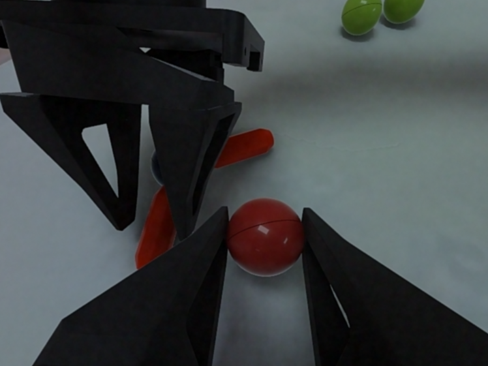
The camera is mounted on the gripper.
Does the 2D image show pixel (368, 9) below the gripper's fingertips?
no

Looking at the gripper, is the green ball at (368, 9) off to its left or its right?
right

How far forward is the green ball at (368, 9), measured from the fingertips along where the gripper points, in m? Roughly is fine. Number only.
0.19

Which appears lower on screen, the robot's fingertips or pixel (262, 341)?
pixel (262, 341)

